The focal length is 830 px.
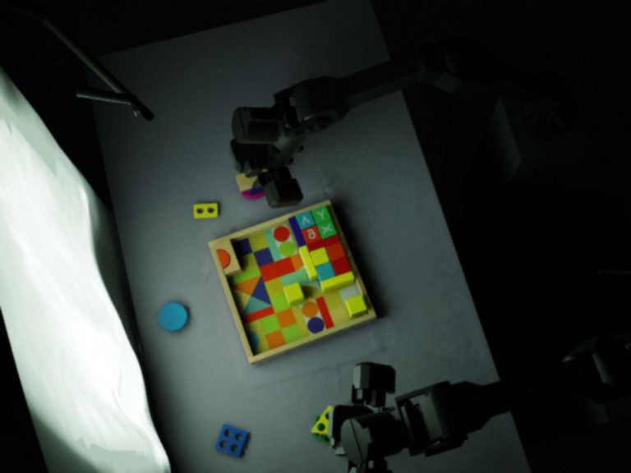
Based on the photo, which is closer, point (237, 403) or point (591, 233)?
point (237, 403)

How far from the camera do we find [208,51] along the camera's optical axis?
5.441 ft

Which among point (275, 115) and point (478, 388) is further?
point (275, 115)

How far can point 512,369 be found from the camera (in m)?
1.98

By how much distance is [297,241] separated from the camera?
58.89 inches

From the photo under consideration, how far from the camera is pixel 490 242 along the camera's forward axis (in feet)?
6.80

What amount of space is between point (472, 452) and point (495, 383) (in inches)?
16.22

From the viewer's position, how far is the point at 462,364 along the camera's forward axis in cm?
146.0

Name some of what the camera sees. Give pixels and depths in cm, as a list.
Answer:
- light blue disc [177, 315]: 147.6 cm
- blue square [232, 442]: 141.4 cm
- yellow bar [332, 285]: 147.0 cm

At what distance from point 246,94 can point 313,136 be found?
0.524ft

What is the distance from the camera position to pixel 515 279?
204.4cm

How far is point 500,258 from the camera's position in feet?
6.76

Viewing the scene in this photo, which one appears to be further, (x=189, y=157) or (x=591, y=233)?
(x=591, y=233)

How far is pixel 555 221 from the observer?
2.09 m

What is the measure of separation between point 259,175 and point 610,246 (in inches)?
41.37

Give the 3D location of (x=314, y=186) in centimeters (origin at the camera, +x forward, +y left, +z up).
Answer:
(156.6, 0.2, 9.4)

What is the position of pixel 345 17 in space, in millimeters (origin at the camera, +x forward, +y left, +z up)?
(1680, -61, 443)

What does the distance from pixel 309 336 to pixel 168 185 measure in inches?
15.71
